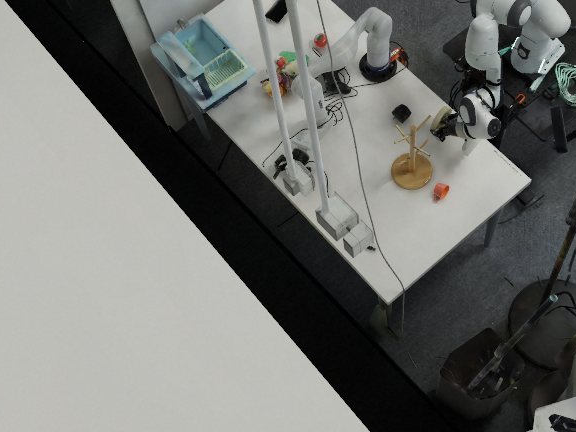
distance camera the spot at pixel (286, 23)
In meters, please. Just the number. 3.62
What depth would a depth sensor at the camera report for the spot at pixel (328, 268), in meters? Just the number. 3.91
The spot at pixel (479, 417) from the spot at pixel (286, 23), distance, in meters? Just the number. 1.92
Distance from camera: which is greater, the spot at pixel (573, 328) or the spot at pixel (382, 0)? spot at pixel (382, 0)
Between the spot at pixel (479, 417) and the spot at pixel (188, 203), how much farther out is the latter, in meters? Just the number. 0.63
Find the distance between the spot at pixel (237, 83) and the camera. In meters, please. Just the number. 3.40
